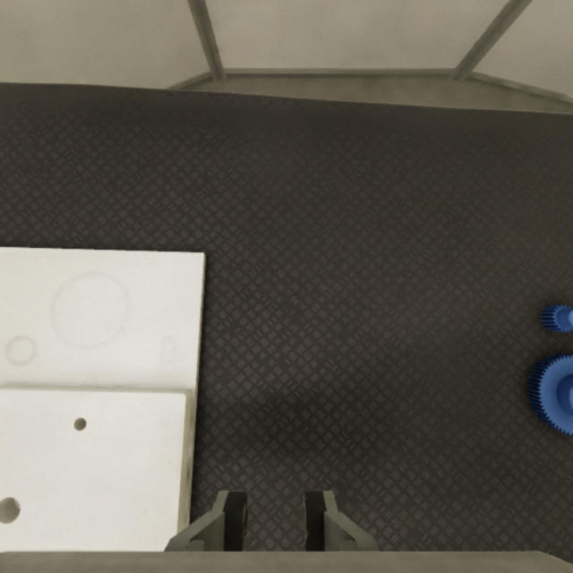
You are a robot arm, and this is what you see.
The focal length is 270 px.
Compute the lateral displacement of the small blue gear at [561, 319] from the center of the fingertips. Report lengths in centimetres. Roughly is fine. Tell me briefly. Something like 23 cm right.
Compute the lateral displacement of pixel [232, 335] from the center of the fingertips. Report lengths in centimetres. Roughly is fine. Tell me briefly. Something like 4 cm left.
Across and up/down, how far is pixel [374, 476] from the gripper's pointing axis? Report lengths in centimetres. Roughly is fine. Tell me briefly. The gripper should go 8 cm right and 3 cm down.
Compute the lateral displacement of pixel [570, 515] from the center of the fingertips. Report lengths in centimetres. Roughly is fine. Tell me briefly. Something like 23 cm right.
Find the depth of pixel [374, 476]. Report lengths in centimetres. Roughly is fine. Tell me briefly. Roughly 21 cm.
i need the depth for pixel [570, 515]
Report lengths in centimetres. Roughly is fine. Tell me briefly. It's roughly 21 cm from the lens.
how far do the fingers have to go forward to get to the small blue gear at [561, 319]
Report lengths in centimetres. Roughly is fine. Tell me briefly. About 7 cm, forward only.
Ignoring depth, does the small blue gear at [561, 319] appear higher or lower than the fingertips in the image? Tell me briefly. The small blue gear at [561, 319] is higher in the image.
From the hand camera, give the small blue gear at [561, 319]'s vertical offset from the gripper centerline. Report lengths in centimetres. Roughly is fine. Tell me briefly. Looks like 9 cm up.
